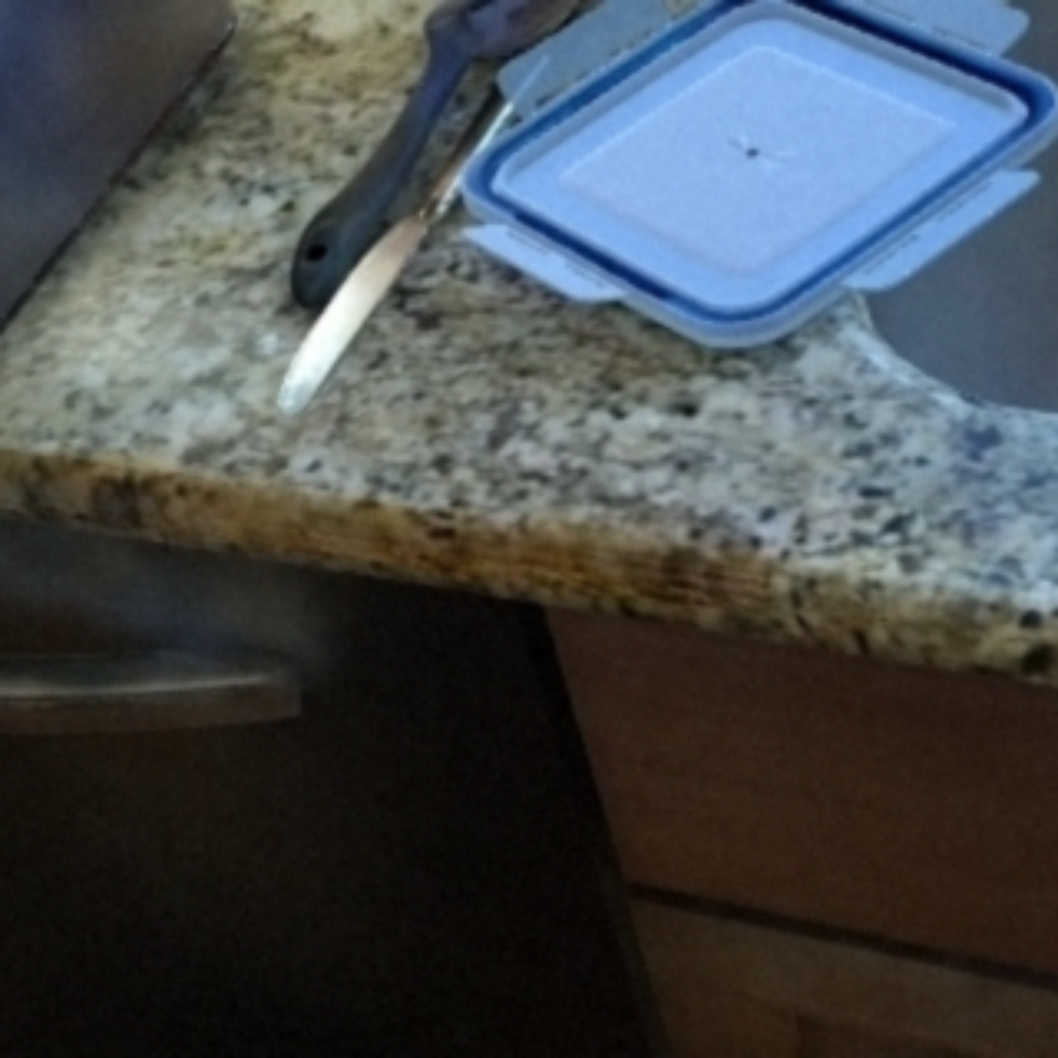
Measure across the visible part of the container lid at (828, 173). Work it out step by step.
Physical size ≈ 21.4 cm
Opposite edges: (460, 173), (1037, 173)
Size in pixels = 1037 - 460 = 577 px
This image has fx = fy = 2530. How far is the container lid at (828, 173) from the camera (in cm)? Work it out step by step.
Depth = focal length × physical size / size in pixels = 2530 × 21.4 / 577 = 93.8 cm
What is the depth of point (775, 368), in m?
0.844
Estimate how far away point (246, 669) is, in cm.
96.3
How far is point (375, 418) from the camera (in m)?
0.882
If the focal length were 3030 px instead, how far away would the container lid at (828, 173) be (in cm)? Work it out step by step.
Depth = focal length × physical size / size in pixels = 3030 × 21.4 / 577 = 112.4 cm
